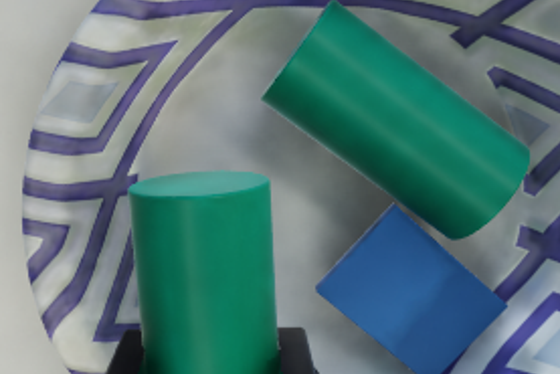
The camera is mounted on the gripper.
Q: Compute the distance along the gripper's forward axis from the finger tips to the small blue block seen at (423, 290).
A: 2 cm
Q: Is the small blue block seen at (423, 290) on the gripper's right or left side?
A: right
